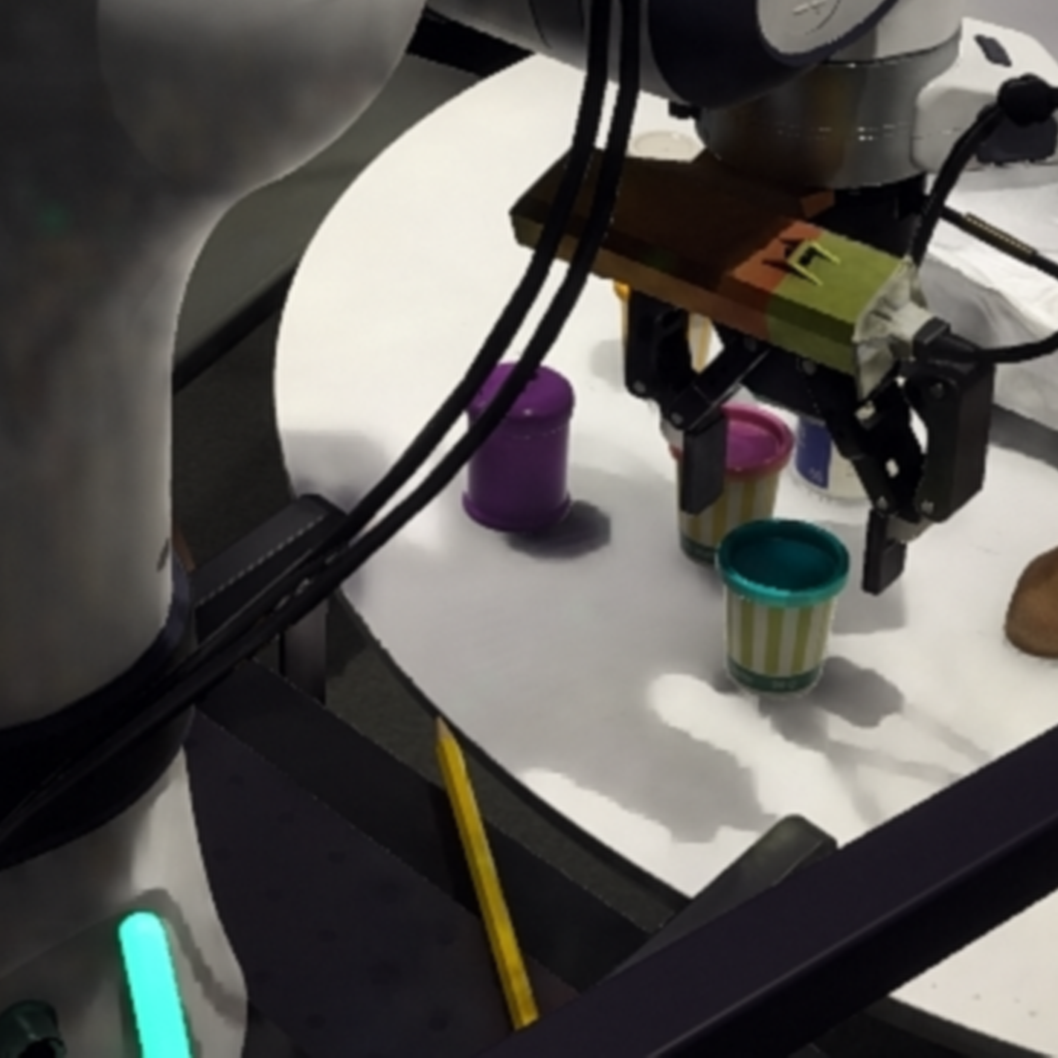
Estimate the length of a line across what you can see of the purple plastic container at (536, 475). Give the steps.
Physical size: about 4.1 cm
Edge pixels: (468, 479), (566, 476)
Apparent size = sqrt((566 - 468)^2 + (479 - 476)^2) = 98 px
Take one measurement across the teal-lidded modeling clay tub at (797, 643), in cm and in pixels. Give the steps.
Physical size: about 3.8 cm
Edge pixels: (726, 639), (825, 650)
Apparent size = sqrt((825 - 726)^2 + (650 - 639)^2) = 100 px
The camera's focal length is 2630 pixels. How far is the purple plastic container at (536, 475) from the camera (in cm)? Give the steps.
Distance from the camera = focal length * physical size / apparent size = 2630 * 4.1 / 98 = 110.0 cm
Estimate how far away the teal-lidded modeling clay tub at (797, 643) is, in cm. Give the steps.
Distance from the camera = focal length * physical size / apparent size = 2630 * 3.8 / 100 = 99.9 cm
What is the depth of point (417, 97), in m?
2.23
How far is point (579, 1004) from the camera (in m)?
0.44
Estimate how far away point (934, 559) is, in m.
1.10
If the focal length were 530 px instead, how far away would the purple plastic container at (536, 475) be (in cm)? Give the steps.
Distance from the camera = focal length * physical size / apparent size = 530 * 4.1 / 98 = 22.2 cm
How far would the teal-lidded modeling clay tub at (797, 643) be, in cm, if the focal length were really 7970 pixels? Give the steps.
Distance from the camera = focal length * physical size / apparent size = 7970 * 3.8 / 100 = 302.9 cm
